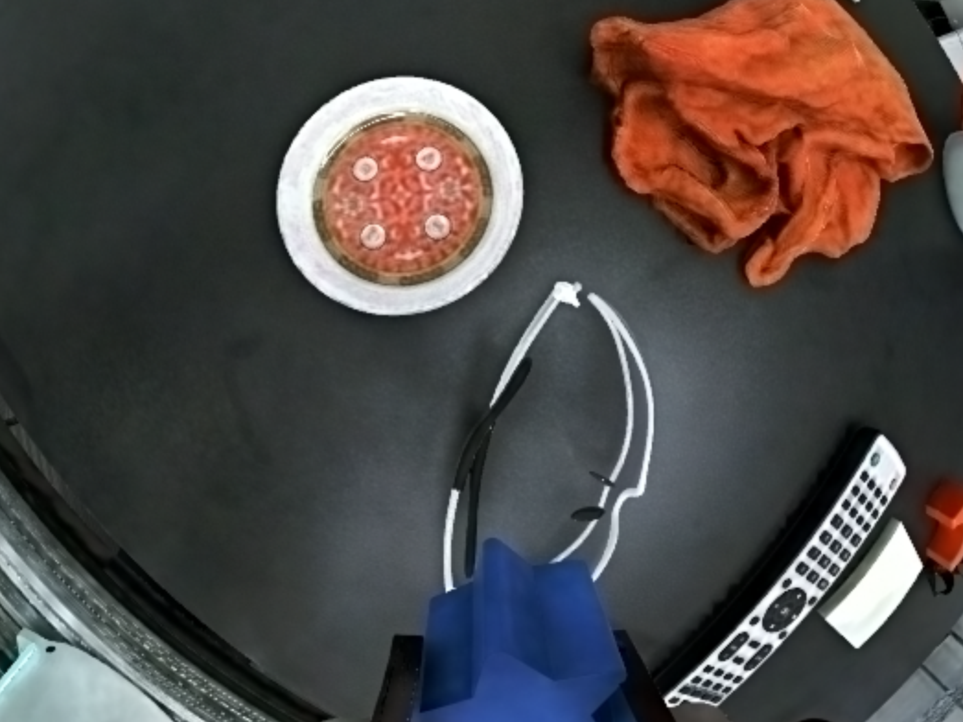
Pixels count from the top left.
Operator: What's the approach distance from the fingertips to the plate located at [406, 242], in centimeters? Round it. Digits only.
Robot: 7
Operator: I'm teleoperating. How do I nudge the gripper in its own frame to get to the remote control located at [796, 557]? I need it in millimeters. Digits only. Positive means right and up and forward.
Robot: [+151, -26, +81]
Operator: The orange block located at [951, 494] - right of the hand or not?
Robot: yes
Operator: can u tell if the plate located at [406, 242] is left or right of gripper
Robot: left
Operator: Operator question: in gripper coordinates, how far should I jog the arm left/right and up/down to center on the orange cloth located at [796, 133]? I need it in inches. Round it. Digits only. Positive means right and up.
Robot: [+5, +6]
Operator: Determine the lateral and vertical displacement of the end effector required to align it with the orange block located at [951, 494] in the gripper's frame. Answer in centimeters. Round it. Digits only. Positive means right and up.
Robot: [+32, -2]
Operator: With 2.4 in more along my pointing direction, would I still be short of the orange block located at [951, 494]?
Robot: yes
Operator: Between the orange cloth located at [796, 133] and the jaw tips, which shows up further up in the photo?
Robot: the orange cloth located at [796, 133]
